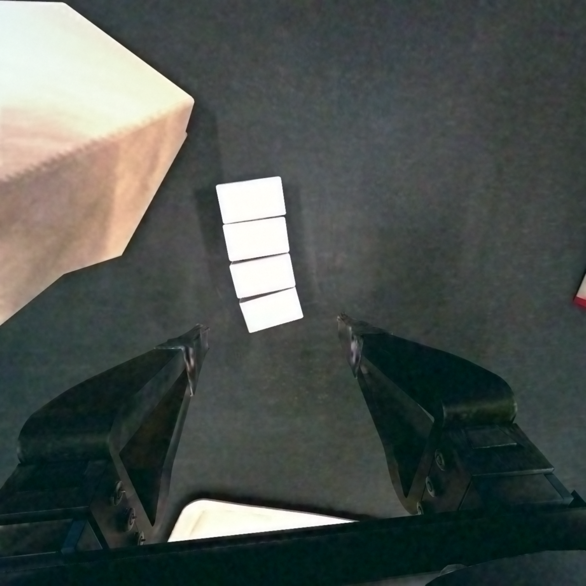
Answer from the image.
(1) Compute the up-down displacement of the surface at (x=78, y=257) from the gripper's pointing axis in the gripper's own frame. Answer in millimetres. Positive means up.
Solution: 30
(2) Compute the up-down displacement of the surface at (x=376, y=234) from the gripper's pointing axis in the gripper's own frame. Answer in millimetres. Use signs: + is up.
Solution: 12
(3) Compute the up-down displacement of the surface at (x=214, y=501) from the gripper's pointing axis in the gripper's own frame. Answer in millimetres. Positive means up.
Solution: -194
(4) Looking at the image, how far left or right of the fingertips is the surface at (x=376, y=234) in millimetres? Positive means left.
Solution: -80
(5) Could you tell me how far to the left or right the surface at (x=78, y=257) is from the fingers in millimetres? Positive means left.
Solution: 91
(6) sideways move needed to align with the surface at (x=214, y=501) in millimetres? Count left as positive.
Solution: 57
